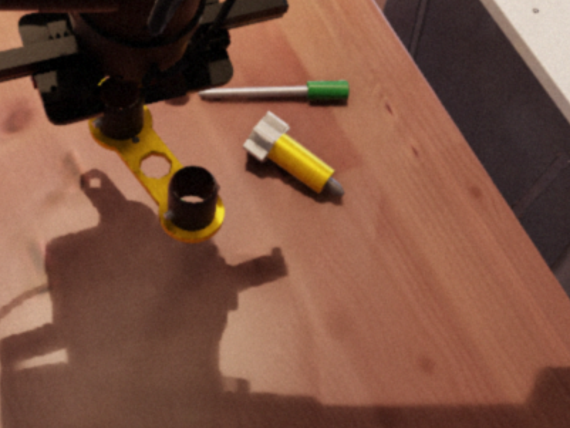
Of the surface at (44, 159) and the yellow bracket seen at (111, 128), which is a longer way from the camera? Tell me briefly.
The more distant is the surface at (44, 159).
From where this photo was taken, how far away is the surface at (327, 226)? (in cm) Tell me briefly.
It's about 68.8 cm away.
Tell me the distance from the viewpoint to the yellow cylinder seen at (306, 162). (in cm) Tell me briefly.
About 68.6 cm.
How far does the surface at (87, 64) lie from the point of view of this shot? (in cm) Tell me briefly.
Somewhere near 51.3 cm.
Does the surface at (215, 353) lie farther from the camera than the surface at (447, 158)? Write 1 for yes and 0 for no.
0
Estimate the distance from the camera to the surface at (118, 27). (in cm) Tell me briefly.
44.8 cm or so.
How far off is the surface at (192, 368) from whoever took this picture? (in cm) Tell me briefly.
About 62.6 cm from the camera.
